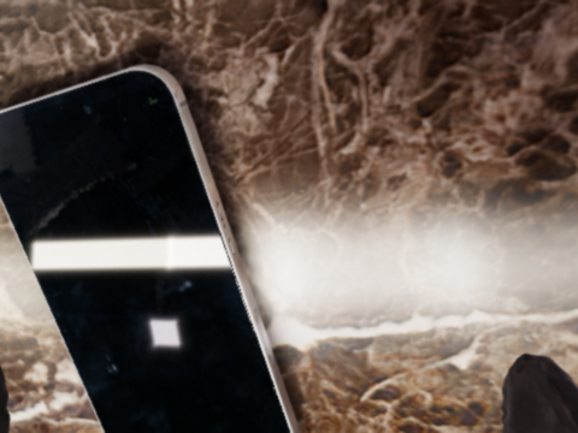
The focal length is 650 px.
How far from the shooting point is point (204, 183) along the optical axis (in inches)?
7.71

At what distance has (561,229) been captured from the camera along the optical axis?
199 millimetres

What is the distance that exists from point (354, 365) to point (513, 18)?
0.119 metres

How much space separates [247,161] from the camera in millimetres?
205

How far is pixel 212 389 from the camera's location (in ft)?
0.725

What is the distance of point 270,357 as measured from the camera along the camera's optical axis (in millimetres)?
216

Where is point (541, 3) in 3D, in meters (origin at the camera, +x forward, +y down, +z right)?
(0.180, -0.058, 0.068)

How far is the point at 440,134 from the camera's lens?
0.194 metres

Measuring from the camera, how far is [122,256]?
20.9 cm

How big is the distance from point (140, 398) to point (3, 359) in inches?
2.30

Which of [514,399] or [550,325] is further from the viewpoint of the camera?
[550,325]

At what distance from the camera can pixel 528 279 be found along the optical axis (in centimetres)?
20.5

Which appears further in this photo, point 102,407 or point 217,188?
point 102,407

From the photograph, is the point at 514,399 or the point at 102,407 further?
the point at 102,407

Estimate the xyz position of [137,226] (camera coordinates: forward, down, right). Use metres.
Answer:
(0.205, 0.003, -0.048)

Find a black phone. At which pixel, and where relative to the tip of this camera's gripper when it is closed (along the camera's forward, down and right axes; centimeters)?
[157, 288], offset (9.2, -0.6, -3.6)

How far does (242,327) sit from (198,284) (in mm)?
20

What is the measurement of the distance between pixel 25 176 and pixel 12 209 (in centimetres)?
1.4
